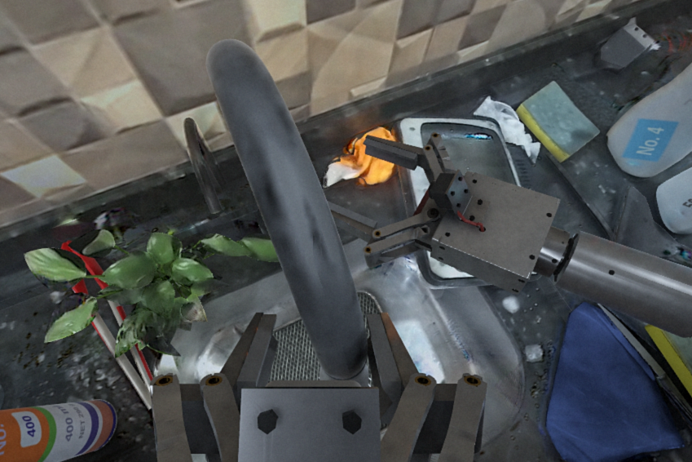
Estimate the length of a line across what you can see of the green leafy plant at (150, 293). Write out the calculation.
Real span: about 12.6 cm
Edge pixels: (149, 347), (152, 232)
Span in pixels = sqrt((152 - 149)^2 + (347 - 232)^2) = 115 px
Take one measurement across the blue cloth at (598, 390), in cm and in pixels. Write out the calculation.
Real span: about 14.1 cm
Edge pixels: (546, 415), (649, 367)
Span in pixels = sqrt((649 - 546)^2 + (415 - 367)^2) = 114 px
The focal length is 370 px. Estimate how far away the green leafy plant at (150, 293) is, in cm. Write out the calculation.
Depth = focal length * real span / span in pixels = 370 * 12.6 / 115 = 40.5 cm
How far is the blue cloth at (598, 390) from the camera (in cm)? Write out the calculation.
Depth = focal length * real span / span in pixels = 370 * 14.1 / 114 = 45.8 cm
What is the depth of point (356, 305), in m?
0.159
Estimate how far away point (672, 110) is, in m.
0.481
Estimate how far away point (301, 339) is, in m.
0.664
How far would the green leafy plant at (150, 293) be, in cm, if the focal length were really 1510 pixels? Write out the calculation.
Depth = focal length * real span / span in pixels = 1510 * 12.6 / 115 = 165.4 cm
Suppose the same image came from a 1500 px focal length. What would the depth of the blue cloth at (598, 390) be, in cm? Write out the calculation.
Depth = focal length * real span / span in pixels = 1500 * 14.1 / 114 = 185.5 cm
